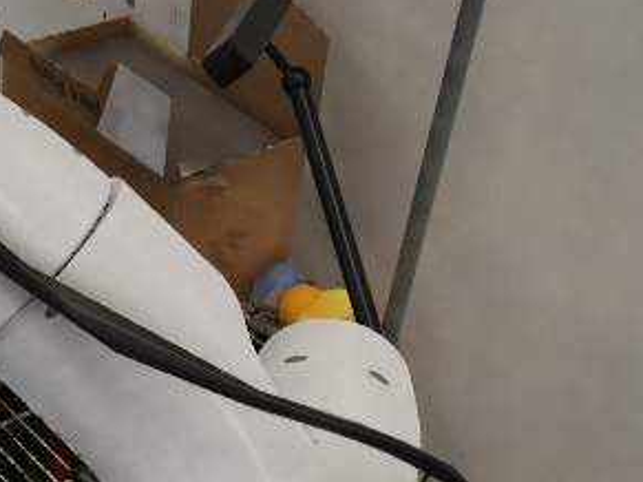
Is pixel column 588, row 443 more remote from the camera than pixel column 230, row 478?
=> yes
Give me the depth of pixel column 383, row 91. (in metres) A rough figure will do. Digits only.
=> 1.5
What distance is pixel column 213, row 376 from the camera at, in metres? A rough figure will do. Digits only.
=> 0.5
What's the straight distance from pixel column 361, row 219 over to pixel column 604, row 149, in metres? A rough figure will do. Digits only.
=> 0.4
